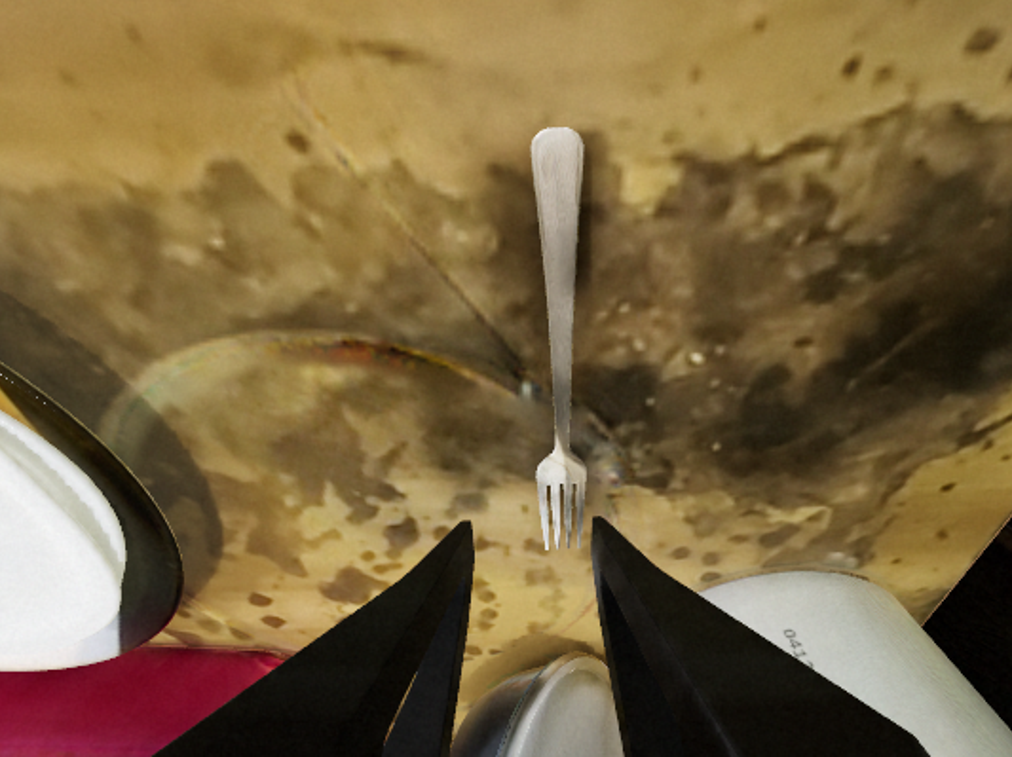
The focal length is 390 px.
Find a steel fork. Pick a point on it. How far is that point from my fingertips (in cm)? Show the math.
Where the fingertips would meet: pixel (532, 537), depth ≈ 11.2 cm
Steel fork: pixel (555, 203), depth ≈ 12.9 cm
Forward = object depth - fingertip depth = 12.9 - 11.2 = 1.7 cm
Right of the fingertips ≈ 0.7 cm
Down from the fingertips ≈ -10.4 cm
Distance = √(forward² + right² + down²) = √(1.7² + 0.7² + (-10.4)²) = 10.6 cm
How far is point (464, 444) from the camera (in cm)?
18.5
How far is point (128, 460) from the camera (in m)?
0.186
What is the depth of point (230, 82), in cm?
11.5
